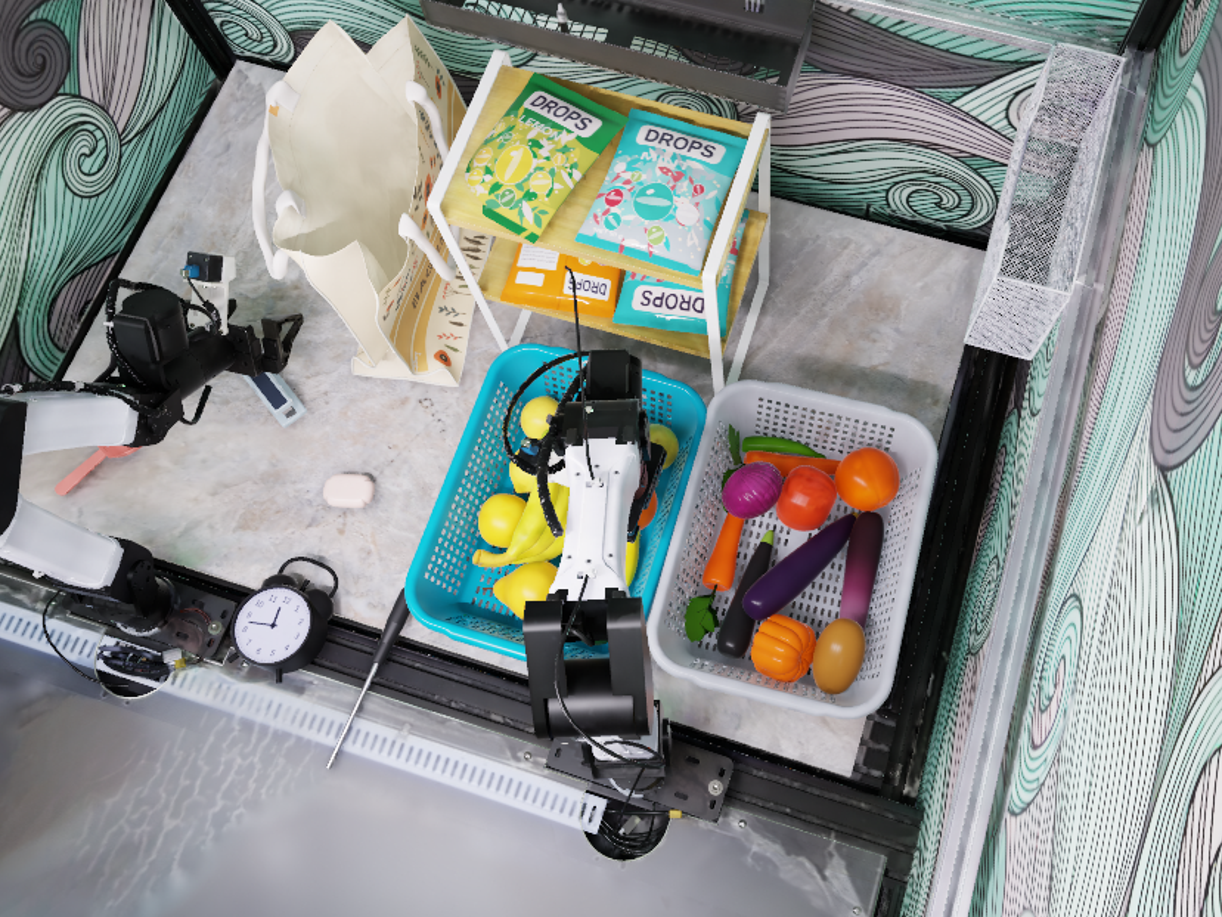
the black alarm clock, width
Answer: 0.3 feet
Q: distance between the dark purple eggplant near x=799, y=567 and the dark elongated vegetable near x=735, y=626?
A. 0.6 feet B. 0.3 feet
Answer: B
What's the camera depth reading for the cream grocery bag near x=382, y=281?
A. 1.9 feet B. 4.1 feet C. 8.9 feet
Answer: B
